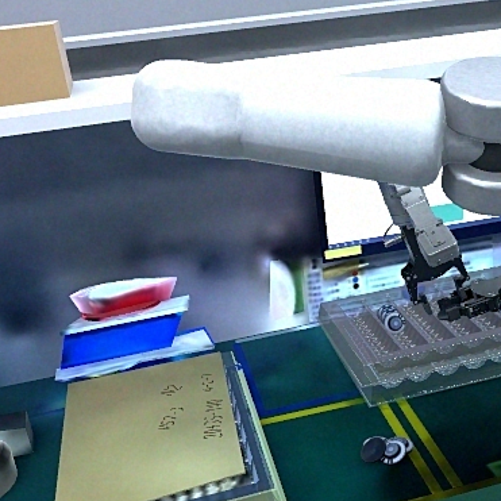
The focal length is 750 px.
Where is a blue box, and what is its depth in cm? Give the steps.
Location: (164, 330)
Endpoints: (62, 352), (176, 328)
Size in pixels = sqrt((176 - 62)^2 + (352 - 328)^2) = 116 px
Real size: about 19.4 cm
Distance from the camera = focal length * real size / size in pixels = 750 * 19.4 / 116 = 125.4 cm
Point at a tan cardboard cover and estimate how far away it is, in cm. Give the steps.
Location: (182, 444)
Endpoints: (59, 457), (234, 420)
Size in pixels = sqrt((234 - 59)^2 + (457 - 420)^2) = 179 px
Real size: about 23.4 cm
Distance from the camera = focal length * real size / size in pixels = 750 * 23.4 / 179 = 98.0 cm
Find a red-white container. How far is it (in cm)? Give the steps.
Location: (139, 293)
Endpoints: (75, 304), (175, 283)
Size in pixels = sqrt((175 - 75)^2 + (304 - 283)^2) = 102 px
Real size: about 17.4 cm
Distance from the camera = focal length * real size / size in pixels = 750 * 17.4 / 102 = 127.9 cm
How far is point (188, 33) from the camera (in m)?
2.546
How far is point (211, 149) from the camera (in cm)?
70.9
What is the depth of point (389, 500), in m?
0.982
